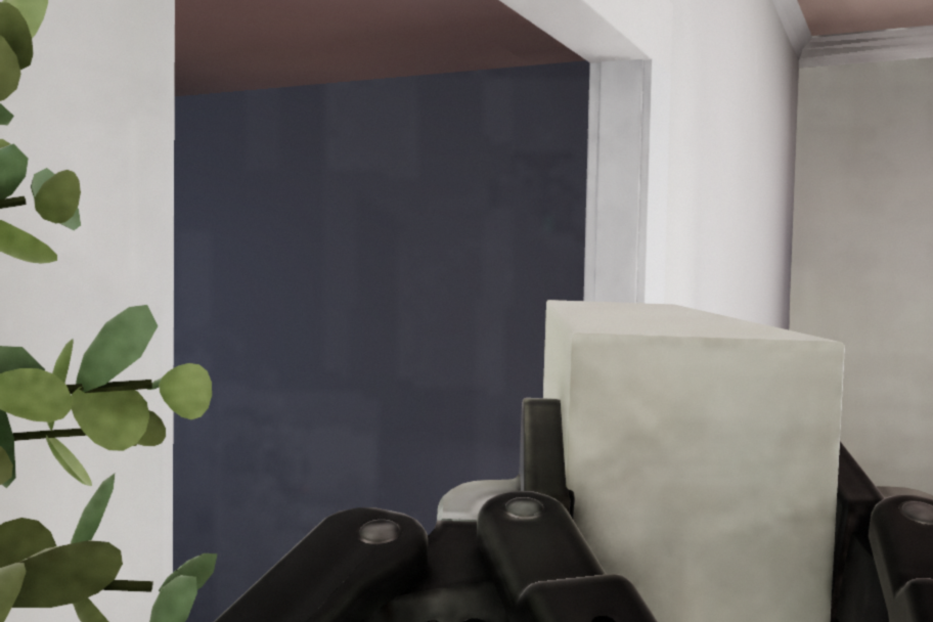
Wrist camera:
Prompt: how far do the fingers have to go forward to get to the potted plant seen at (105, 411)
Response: 0.6 cm.

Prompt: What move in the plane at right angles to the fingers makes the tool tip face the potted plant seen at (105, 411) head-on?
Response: 9.9 cm to the left / 0.6 cm up.

